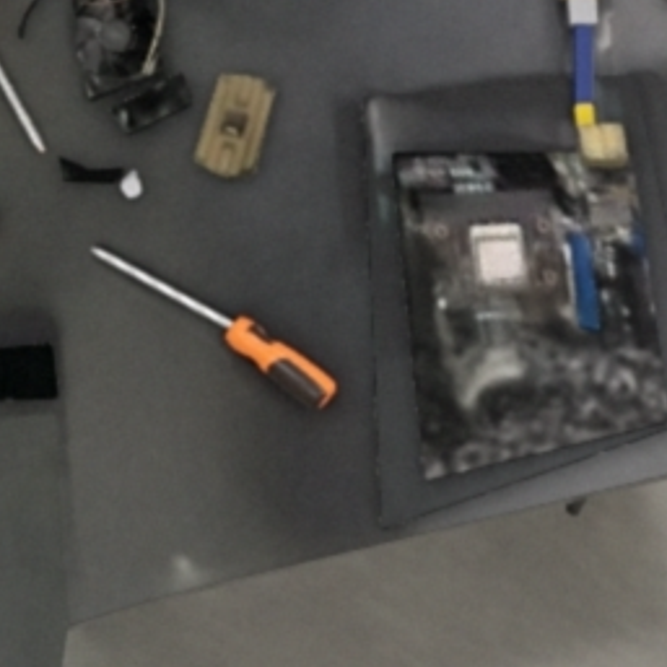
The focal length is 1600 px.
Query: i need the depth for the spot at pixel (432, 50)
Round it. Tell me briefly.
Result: The spot at pixel (432, 50) sits 1.6 m from the camera.
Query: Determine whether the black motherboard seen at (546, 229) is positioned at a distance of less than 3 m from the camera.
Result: yes
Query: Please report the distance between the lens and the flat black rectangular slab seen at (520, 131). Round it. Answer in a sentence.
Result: In this image, the depth of the flat black rectangular slab seen at (520, 131) is roughly 1.5 m.
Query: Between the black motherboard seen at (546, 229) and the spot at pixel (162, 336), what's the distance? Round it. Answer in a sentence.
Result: The real-world distance between the black motherboard seen at (546, 229) and the spot at pixel (162, 336) is approximately 0.4 m.
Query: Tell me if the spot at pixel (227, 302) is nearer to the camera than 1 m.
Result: no
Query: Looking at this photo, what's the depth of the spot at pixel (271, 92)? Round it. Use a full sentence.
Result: The camera's distance to the spot at pixel (271, 92) comes out to 1.6 m.
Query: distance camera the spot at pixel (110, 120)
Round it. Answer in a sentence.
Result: From the lens, the spot at pixel (110, 120) is about 1.6 m away.
